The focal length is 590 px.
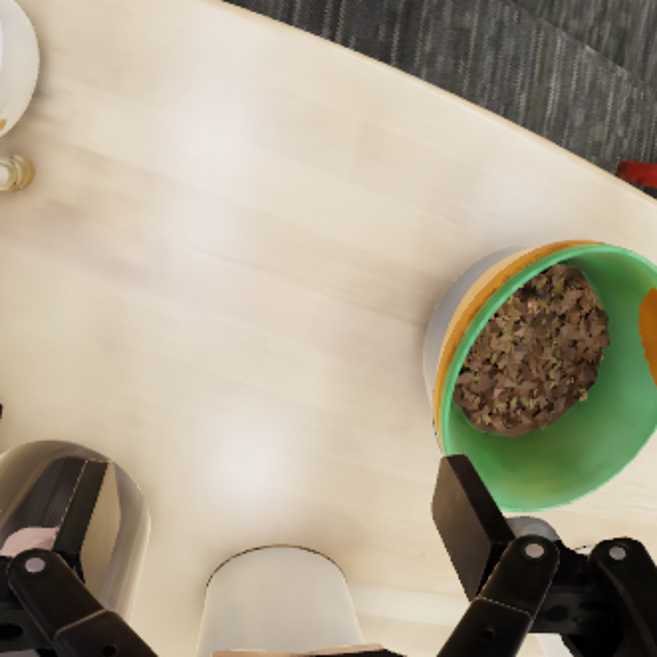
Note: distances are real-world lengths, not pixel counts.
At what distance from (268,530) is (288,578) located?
0.03m

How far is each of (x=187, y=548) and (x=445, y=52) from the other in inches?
45.55

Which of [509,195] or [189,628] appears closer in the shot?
[509,195]

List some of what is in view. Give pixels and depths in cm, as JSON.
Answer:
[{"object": "green bowl", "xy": [568, 449], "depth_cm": 27.3}]

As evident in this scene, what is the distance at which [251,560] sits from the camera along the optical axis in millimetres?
303

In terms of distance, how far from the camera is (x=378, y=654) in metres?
0.10

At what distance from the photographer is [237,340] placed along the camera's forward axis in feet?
0.88

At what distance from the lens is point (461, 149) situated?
0.25 metres

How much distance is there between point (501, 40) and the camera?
1.16 metres

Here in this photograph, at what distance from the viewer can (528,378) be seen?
0.27 meters

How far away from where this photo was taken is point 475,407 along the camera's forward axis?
271 millimetres

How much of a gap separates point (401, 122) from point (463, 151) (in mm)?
32

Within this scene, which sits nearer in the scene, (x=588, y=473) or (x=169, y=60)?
(x=169, y=60)

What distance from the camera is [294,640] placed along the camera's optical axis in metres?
0.24

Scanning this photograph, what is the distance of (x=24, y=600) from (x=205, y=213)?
0.608ft

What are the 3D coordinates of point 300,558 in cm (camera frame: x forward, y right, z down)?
(30.5, -1.2, 12.6)

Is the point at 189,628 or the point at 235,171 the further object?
the point at 189,628

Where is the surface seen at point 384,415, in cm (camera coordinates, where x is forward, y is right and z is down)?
(29.4, 2.8, 4.4)
